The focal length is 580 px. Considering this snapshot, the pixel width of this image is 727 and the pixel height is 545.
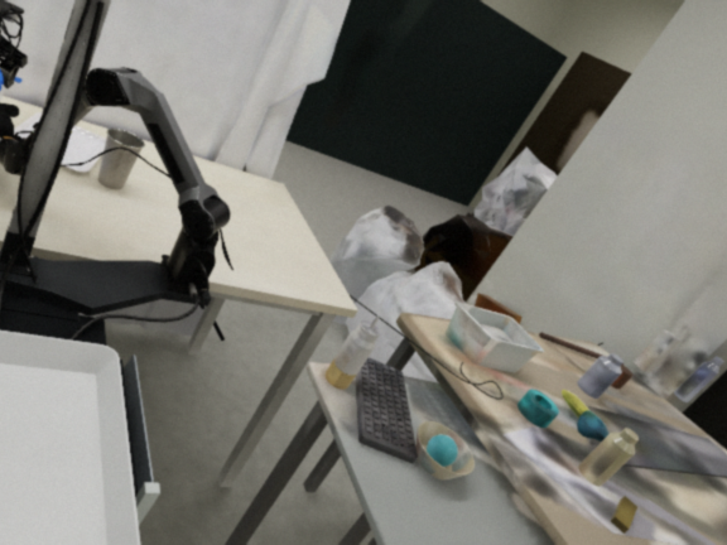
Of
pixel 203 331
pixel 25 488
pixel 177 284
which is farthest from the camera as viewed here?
pixel 203 331

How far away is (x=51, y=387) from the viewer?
29.84 inches

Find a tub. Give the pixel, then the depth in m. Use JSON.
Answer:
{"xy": [466, 327], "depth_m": 1.602}

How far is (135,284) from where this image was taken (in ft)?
3.362

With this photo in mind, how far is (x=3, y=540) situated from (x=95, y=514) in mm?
98

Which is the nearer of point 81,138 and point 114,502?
point 114,502

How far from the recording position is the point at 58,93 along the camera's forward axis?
780 millimetres

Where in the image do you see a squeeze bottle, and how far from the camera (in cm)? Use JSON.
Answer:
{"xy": [359, 347], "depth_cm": 123.5}

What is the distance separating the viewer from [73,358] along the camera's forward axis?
0.800 meters

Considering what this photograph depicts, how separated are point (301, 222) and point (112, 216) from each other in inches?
24.68

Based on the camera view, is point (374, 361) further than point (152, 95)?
Yes

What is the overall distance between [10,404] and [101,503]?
0.595 feet

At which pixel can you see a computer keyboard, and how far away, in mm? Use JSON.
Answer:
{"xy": [390, 410], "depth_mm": 1278}

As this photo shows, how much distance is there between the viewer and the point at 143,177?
4.825ft

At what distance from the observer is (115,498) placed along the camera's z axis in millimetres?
656

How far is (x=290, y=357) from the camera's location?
1546 mm

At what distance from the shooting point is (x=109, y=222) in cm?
121.4

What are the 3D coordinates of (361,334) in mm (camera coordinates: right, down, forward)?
(-6, 134, 1233)

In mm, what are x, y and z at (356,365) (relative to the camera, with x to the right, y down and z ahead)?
(-17, 202, 1257)

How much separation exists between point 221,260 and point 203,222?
1.029ft
